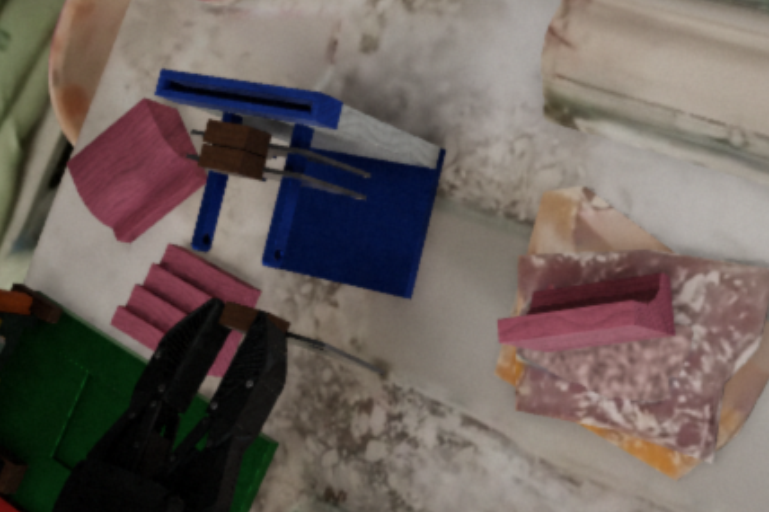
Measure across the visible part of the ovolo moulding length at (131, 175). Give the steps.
True span ~ 9.9 cm
Edges: (88, 210), (186, 131)
Span in the image = sqrt((186 - 88)**2 + (210 - 131)**2) = 126 px
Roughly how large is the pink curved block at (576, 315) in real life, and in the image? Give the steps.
True span ~ 11.1 cm
Edges: (497, 326), (671, 303)
Span in the image = sqrt((671 - 497)**2 + (326 - 303)**2) = 176 px
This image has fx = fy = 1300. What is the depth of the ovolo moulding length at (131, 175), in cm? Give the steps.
Depth = focal length * true span / span in the image = 1300 * 9.9 / 126 = 102.1 cm
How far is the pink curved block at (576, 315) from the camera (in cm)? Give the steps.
Depth = focal length * true span / span in the image = 1300 * 11.1 / 176 = 82.0 cm
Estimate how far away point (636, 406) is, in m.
0.832
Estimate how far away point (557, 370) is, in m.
0.860
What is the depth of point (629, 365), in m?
0.839
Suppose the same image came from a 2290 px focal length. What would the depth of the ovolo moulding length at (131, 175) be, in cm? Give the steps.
Depth = focal length * true span / span in the image = 2290 * 9.9 / 126 = 179.9 cm
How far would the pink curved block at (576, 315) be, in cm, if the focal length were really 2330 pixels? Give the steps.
Depth = focal length * true span / span in the image = 2330 * 11.1 / 176 = 146.9 cm
